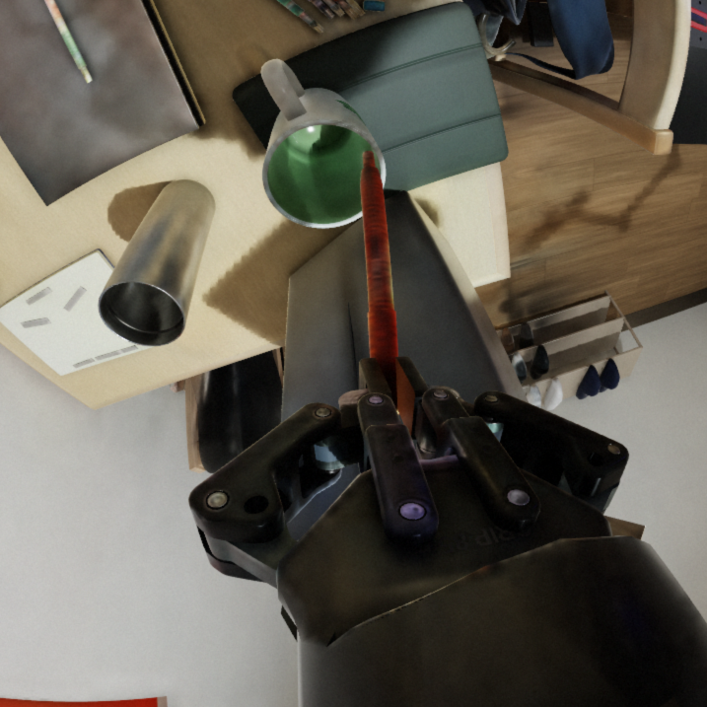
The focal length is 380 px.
horizontal and vertical TCP correction for the wooden furniture at (643, 92) (inches)	right 12.5; up 9.9
the steel tumbler at (167, 287) side relative to gripper (left/right)	left
lateral and vertical TCP move to the dark grey laptop at (52, 106) (inches)	left 12.0; up 8.6
the white mug at (318, 153) offset from gripper (L/R) (inches)	left 1.0
axial distance tip to the dark grey laptop at (52, 106) (inches)	7.8
